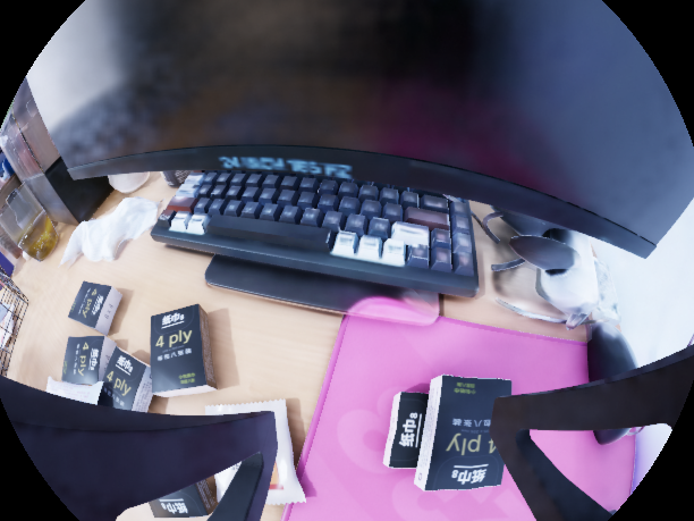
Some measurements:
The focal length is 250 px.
is the point at [312, 418] behind the white crumpled cloth at [95, 237] depth-wise
No.

distance from camera to the black tissue pack at [98, 313]?
Approx. 15.2 centimetres.

How far is it from the white crumpled cloth at [95, 237] over to the black tissue pack at [98, 313]?
Approx. 12.1 centimetres.

